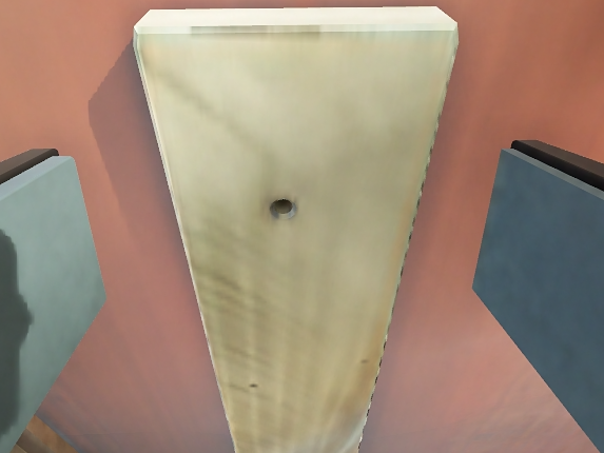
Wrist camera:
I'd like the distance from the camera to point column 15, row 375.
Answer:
0.05 m, roughly.
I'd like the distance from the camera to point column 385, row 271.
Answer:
0.10 m, roughly.
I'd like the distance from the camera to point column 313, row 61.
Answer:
0.06 m, roughly.
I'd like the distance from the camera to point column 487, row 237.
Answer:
0.07 m, roughly.
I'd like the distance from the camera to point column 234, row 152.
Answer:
0.07 m, roughly.
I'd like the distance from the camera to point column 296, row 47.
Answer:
0.06 m, roughly.
